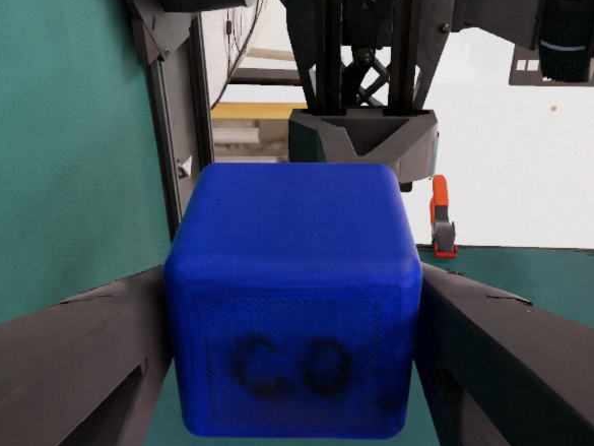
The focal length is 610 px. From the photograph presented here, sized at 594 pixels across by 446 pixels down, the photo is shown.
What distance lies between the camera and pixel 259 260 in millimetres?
92

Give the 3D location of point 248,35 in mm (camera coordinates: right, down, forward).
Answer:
(-107, -412, 1332)

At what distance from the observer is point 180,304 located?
3.70 inches

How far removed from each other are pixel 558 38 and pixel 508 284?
1.726 feet

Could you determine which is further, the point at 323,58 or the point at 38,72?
the point at 38,72

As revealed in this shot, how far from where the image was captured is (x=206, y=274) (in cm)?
9.2

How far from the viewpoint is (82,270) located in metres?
0.447

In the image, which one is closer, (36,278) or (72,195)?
(36,278)

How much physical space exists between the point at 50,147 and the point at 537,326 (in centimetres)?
37.3

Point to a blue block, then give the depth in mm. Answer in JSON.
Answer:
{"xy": [291, 347], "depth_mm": 97}

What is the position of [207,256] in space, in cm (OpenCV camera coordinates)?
(-1.4, 0.5, 9.3)

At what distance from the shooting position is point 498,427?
0.242ft

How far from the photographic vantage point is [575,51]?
28.0 cm

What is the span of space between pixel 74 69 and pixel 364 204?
0.373 metres

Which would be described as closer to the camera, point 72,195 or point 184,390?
point 184,390

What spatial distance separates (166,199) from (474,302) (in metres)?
0.571

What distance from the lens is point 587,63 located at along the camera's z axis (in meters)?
0.283

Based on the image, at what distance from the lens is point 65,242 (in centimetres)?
41.8
